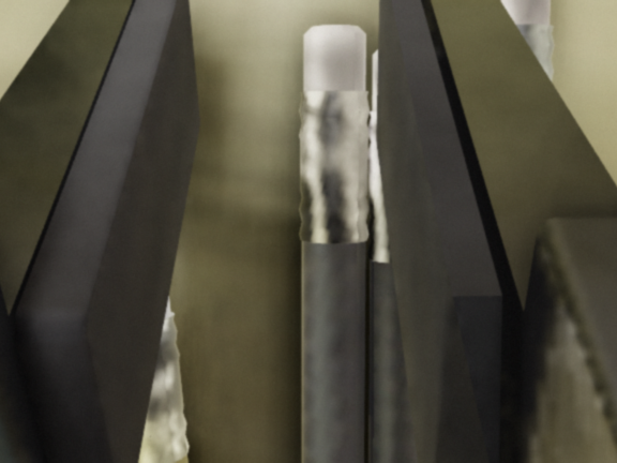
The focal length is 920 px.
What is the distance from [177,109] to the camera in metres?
0.066

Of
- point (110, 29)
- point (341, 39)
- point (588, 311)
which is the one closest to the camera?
point (588, 311)

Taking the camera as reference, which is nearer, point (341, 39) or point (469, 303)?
point (469, 303)

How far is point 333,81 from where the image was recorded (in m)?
0.096

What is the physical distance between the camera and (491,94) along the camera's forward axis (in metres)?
0.052

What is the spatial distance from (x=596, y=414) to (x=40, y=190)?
0.095ft

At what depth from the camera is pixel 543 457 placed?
34 millimetres

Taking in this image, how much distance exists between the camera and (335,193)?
0.318 feet

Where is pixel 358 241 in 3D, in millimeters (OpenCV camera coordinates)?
(5, 1, 98)

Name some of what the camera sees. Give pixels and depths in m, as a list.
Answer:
- dark grey pencil [321, 107]: 0.096 m

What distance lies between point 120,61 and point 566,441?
1.50 inches

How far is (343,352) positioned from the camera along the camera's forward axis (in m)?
0.099

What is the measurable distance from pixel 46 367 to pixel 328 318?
0.061 metres

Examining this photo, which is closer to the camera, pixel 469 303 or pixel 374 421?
pixel 469 303

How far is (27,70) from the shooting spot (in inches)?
2.21

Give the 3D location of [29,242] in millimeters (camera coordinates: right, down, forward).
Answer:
(-13, 1, 42)

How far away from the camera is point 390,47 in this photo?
6.4 cm
